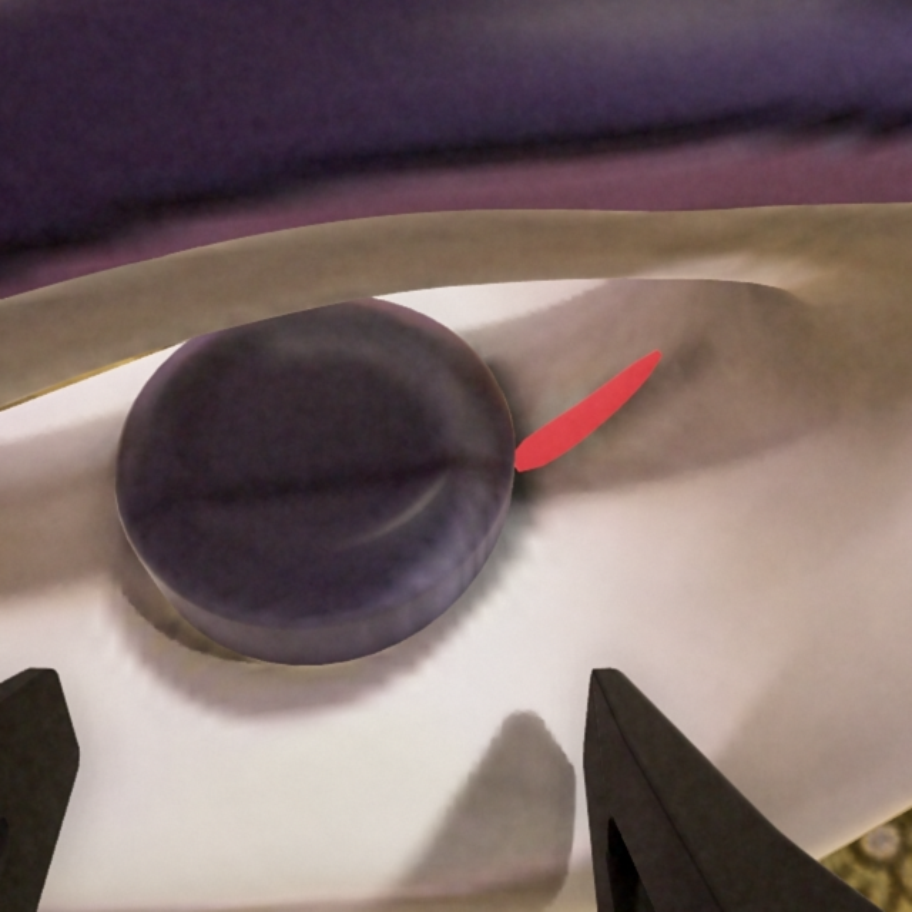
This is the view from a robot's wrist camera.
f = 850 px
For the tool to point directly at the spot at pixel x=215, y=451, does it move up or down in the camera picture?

up

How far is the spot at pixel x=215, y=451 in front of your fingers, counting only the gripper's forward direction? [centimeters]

approximately 2.3 centimetres

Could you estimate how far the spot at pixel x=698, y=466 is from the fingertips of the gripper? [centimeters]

approximately 5.4 centimetres

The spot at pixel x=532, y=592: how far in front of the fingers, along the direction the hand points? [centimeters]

approximately 1.8 centimetres

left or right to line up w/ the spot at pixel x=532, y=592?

right

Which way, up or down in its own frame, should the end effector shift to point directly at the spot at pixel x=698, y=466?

up

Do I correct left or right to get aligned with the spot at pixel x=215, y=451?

left

